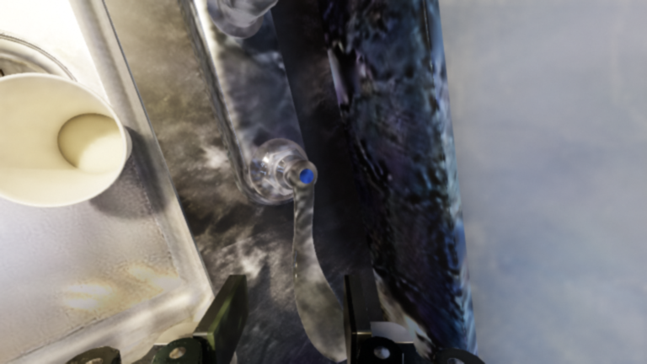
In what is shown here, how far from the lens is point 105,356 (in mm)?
72

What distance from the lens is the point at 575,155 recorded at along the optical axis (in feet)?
0.399

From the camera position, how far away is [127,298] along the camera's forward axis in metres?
0.309

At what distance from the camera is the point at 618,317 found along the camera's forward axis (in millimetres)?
127

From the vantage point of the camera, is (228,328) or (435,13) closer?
(228,328)

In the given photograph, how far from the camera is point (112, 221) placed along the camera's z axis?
0.296 m

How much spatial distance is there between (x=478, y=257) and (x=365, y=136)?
11.4 centimetres

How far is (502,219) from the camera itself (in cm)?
16.1

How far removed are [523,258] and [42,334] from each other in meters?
0.422

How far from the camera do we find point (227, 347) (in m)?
0.097

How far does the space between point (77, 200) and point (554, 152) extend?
0.285 metres

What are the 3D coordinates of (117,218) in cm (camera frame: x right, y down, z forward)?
(-21.7, 3.9, 29.8)

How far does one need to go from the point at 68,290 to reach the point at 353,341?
339 mm

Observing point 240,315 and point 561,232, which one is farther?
point 561,232

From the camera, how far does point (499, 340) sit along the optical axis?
19.1cm

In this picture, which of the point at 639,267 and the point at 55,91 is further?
the point at 55,91

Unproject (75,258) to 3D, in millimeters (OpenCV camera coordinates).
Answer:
(-251, 77, 285)
